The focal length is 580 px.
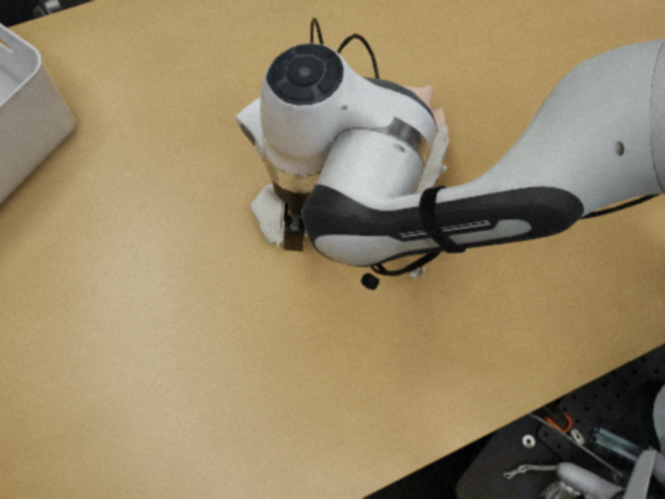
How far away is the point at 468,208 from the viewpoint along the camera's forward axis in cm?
45.3

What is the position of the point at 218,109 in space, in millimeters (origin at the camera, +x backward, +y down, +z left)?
(-943, -230, 186)

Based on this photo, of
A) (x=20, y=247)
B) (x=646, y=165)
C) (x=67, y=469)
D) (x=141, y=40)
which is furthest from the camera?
(x=141, y=40)

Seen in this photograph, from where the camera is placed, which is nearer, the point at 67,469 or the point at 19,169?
the point at 67,469

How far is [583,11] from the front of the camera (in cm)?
106.0

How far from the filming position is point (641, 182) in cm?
41.1

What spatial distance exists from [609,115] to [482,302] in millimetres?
507

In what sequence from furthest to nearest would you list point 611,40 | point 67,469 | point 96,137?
point 611,40
point 96,137
point 67,469

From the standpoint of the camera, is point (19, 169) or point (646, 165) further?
point (19, 169)

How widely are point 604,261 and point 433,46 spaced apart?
459 millimetres

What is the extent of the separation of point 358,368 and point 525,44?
2.117 feet

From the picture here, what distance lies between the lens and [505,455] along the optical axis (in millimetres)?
906

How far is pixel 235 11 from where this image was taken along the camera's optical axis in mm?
1005

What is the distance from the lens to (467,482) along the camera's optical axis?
35.02 inches

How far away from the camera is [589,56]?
102.9cm

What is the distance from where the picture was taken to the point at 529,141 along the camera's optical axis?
1.423ft

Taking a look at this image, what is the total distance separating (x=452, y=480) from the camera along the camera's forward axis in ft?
5.66

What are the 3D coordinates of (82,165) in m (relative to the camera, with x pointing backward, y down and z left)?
(-0.895, -0.131, 0.389)

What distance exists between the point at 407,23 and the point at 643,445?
2.618ft

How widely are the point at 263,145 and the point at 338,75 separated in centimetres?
14.4

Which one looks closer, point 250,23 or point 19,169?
point 19,169

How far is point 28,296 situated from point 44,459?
0.750 ft

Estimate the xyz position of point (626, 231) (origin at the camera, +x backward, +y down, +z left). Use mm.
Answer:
(-928, -29, -468)
